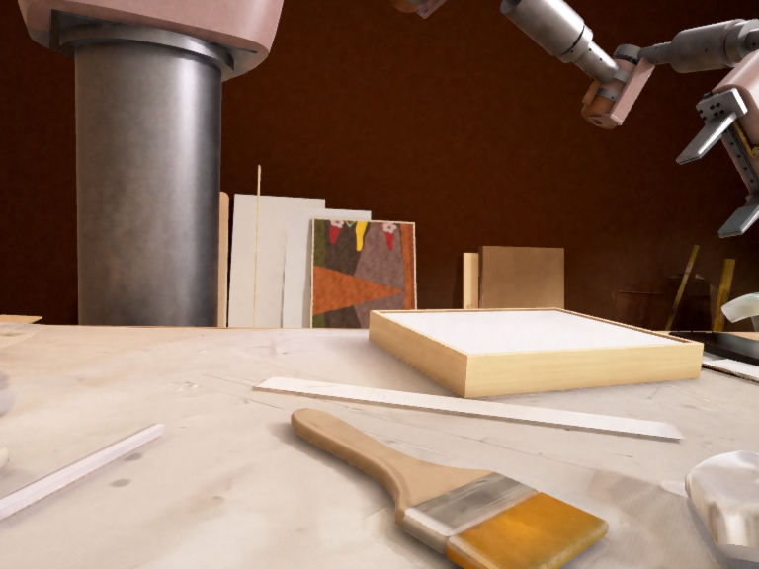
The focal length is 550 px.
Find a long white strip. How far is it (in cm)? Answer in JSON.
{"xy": [669, 431], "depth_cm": 30.9}
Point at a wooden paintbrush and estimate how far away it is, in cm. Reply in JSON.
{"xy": [471, 512], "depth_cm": 19.8}
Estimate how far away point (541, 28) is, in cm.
82.2
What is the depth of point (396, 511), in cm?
20.0
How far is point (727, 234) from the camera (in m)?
0.528
